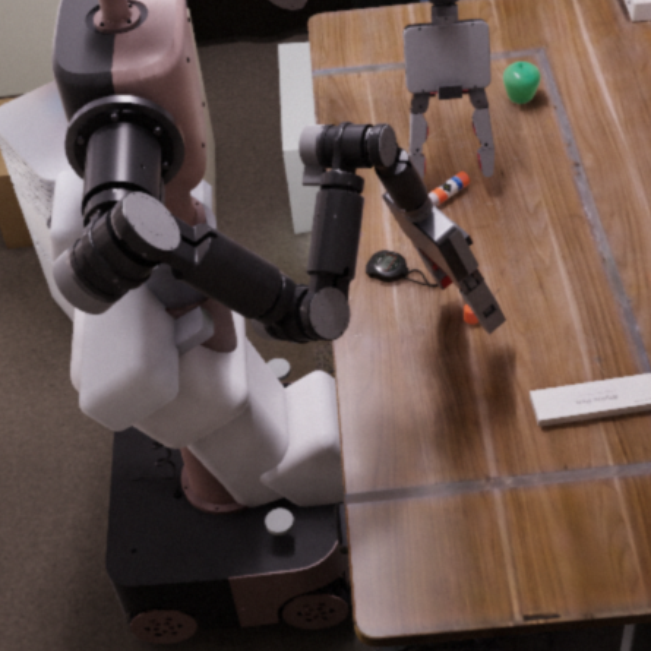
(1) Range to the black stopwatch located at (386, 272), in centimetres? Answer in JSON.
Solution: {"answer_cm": 210}
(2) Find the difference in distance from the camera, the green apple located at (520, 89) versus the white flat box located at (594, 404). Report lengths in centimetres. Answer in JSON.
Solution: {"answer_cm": 48}
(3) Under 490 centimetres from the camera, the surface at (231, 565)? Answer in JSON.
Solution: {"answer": true}
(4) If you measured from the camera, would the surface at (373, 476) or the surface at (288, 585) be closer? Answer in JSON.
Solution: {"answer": "surface at (373, 476)"}
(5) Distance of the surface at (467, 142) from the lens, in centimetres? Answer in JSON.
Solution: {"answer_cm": 234}
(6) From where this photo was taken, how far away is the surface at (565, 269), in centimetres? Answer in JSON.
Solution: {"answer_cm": 210}
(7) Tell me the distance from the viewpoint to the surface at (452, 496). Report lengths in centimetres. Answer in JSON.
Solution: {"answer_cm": 181}
